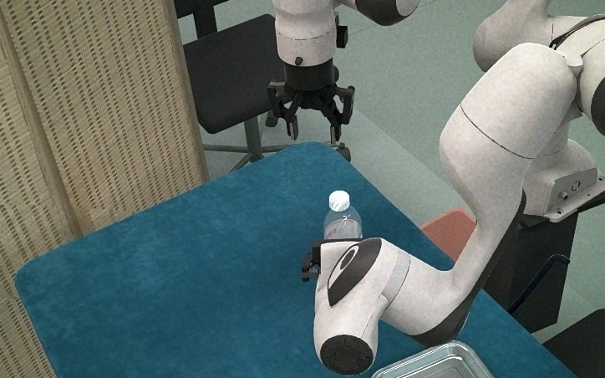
distance camera to point [584, 71] (centimetres) = 95.0
camera-to-point [305, 62] distance (centimetres) = 122.7
point [297, 58] depth from viewpoint (centimetres) = 122.3
dist point [592, 177] to point [297, 58] (centimetres) = 71.6
more remote of point [592, 177] and point [370, 316] = point [592, 177]
depth reading for point [407, 279] (centimetres) = 108.5
